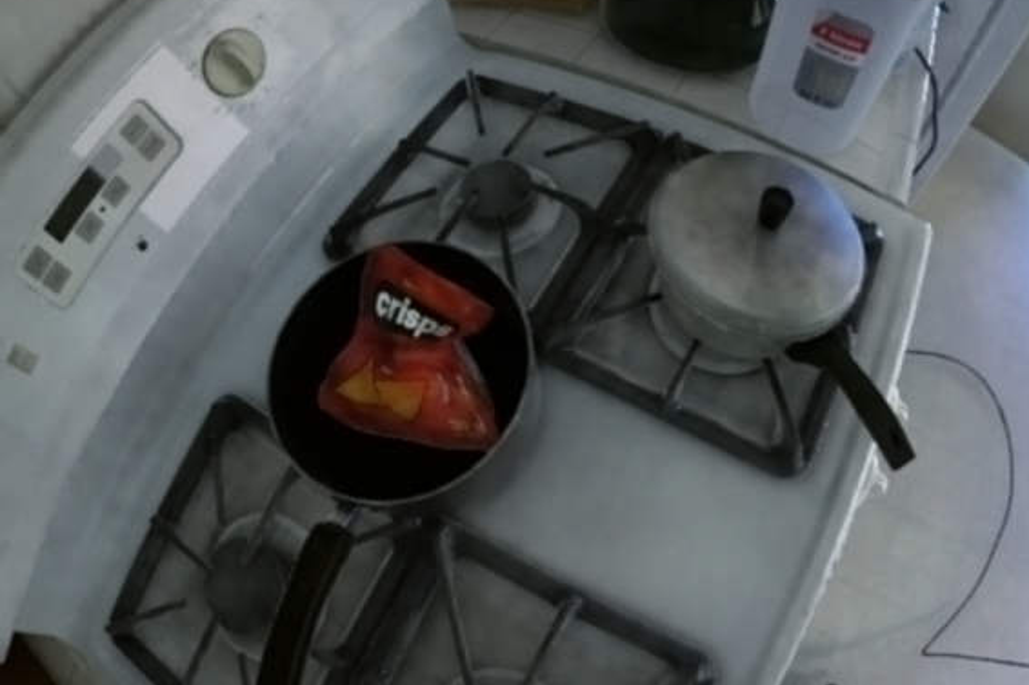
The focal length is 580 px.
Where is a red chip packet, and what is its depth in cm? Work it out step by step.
Location: (417, 333)
Edges: (400, 437), (455, 285)
Apparent span = sqrt((455 - 400)^2 + (437 - 285)^2) = 162 px
Physical span ≈ 10.8 cm
Depth = focal length * physical span / apparent span = 580 * 10.8 / 162 = 38.7 cm
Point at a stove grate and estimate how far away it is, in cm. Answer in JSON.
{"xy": [562, 331], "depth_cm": 43.1}
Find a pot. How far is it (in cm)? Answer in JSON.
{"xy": [840, 371], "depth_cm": 36.1}
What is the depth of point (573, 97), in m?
0.544
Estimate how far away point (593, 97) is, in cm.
54.2
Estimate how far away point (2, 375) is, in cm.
24.4
